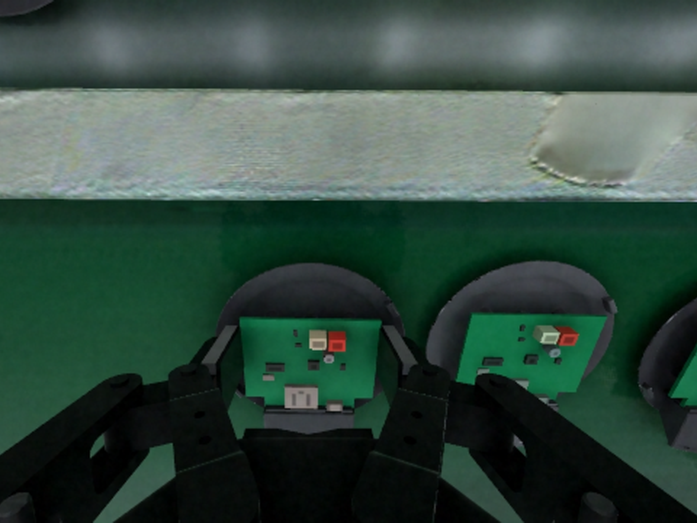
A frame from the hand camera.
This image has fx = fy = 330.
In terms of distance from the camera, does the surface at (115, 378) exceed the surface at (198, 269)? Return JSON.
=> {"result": false}
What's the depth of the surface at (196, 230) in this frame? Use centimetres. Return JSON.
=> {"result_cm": 14.1}
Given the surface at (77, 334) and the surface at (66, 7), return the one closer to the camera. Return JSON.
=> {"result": "surface at (66, 7)"}
